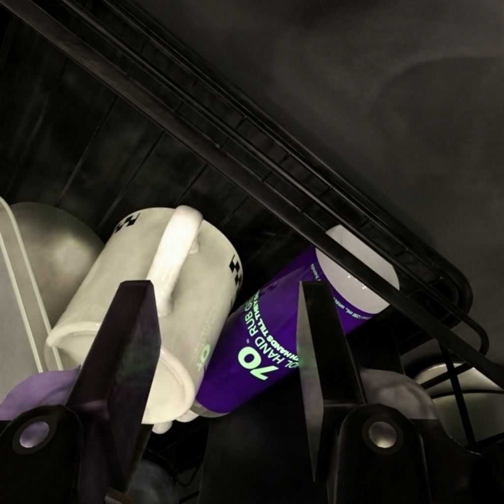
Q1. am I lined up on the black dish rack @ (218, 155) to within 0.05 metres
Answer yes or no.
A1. yes

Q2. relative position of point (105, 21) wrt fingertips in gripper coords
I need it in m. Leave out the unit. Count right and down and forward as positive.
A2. [-0.067, -0.052, 0.164]

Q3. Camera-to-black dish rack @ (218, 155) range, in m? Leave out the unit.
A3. 0.143

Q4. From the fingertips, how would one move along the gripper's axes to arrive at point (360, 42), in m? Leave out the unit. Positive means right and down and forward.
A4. [0.061, -0.043, 0.161]

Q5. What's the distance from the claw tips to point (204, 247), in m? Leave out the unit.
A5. 0.130

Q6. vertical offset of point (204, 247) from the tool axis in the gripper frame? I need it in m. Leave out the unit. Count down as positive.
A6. 0.052

